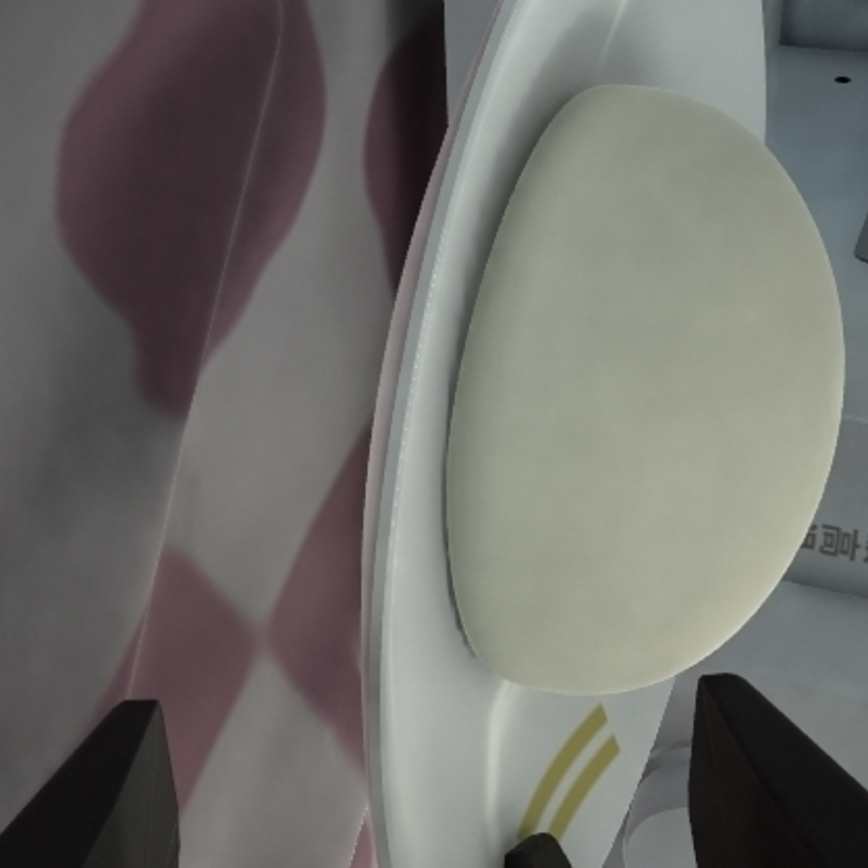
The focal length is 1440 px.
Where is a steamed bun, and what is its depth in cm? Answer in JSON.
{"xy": [632, 364], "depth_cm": 16.7}
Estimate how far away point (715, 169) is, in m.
0.178
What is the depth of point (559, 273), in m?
0.169
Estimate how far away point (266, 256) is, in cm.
28.7
